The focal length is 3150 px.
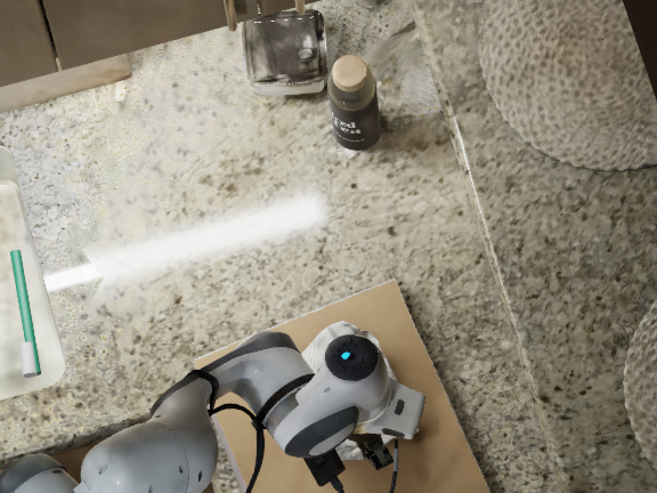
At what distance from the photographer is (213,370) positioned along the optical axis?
161.74 inches

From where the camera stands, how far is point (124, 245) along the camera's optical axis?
15.290ft

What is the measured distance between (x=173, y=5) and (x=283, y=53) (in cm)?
66.0

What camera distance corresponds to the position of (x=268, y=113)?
4723 millimetres

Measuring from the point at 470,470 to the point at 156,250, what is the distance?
58.0cm

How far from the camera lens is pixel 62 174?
4704 millimetres

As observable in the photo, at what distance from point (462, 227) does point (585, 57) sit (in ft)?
1.014

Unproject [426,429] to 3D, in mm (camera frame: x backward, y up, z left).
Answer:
(-4504, -262, -139)

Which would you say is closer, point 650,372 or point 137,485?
point 137,485

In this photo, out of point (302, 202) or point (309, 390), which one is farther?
point (302, 202)

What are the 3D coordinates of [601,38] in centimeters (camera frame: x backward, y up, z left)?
(-461.0, 30.5, -40.0)

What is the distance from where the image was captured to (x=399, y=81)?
4732mm

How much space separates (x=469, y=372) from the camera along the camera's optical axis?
457.0cm

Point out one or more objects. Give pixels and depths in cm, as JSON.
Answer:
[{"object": "black bottle", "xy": [355, 106], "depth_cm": 453.5}]

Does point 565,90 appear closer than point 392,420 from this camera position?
No

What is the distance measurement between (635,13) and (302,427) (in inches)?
50.57

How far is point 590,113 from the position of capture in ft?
14.993

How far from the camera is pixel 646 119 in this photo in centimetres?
456.3
